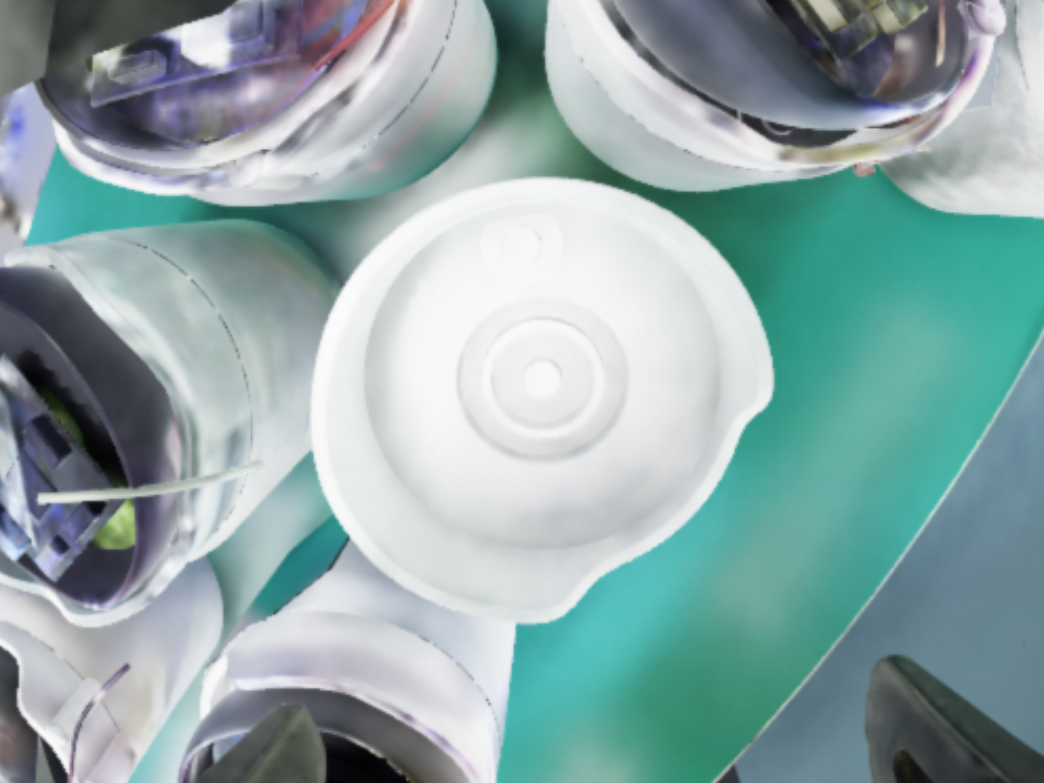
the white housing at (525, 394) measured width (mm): 82
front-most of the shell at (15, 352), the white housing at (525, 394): shell
